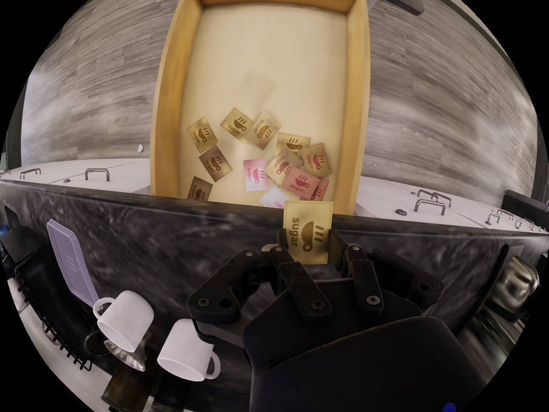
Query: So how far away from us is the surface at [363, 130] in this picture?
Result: 24.2 cm
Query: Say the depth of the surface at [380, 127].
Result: 95.9 cm
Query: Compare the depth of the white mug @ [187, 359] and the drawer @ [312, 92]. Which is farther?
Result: The drawer
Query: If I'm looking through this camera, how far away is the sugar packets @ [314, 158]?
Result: 32.8 cm
